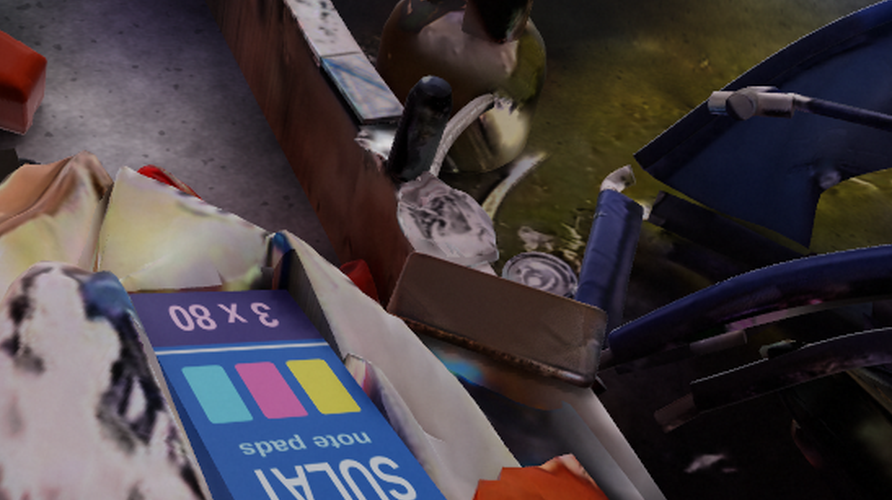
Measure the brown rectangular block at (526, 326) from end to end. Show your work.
True span ~ 16.5 cm
Opposite edges: (396, 283), (601, 351)
Span in the image = sqrt((601 - 396)**2 + (351 - 283)**2) = 216 px
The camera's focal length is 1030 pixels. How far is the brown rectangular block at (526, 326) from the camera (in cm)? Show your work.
Depth = focal length * true span / span in the image = 1030 * 16.5 / 216 = 78.7 cm
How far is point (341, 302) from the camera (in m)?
0.660
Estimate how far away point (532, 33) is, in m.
1.637
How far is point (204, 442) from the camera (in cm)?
54.8
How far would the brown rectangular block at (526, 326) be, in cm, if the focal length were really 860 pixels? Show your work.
Depth = focal length * true span / span in the image = 860 * 16.5 / 216 = 65.7 cm
